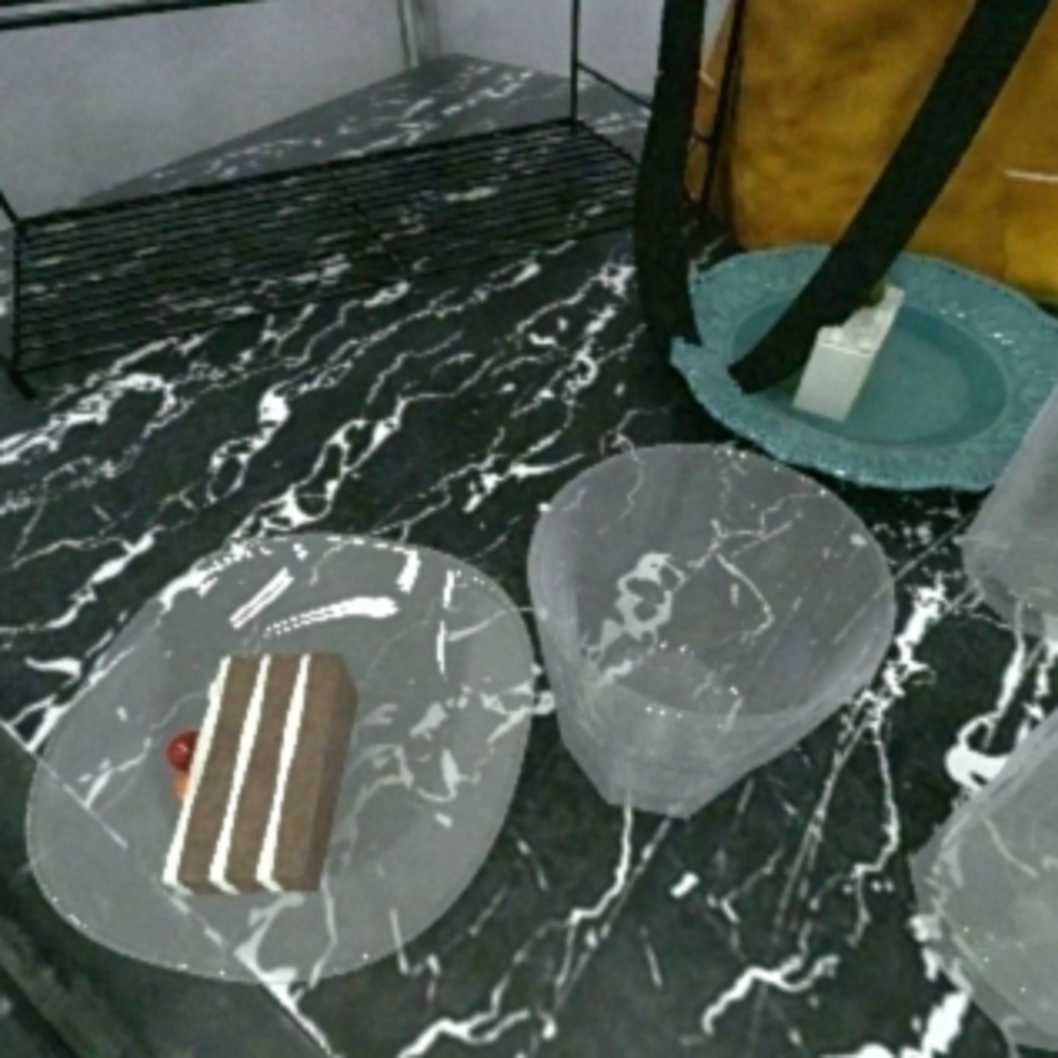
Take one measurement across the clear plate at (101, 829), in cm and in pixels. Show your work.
Physical span ≈ 15.0 cm
Opposite edges: (225, 980), (336, 534)
Apparent span = √((336 - 225)² + (980 - 534)²) = 460 px
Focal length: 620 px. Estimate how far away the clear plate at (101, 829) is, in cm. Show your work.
Distance = focal length × physical span / apparent span = 620 × 15.0 / 460 = 20.2 cm
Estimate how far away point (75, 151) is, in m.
0.500
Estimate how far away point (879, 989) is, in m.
0.173
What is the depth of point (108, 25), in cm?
48.1
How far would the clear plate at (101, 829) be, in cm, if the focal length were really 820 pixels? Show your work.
Distance = focal length × physical span / apparent span = 820 × 15.0 / 460 = 26.7 cm
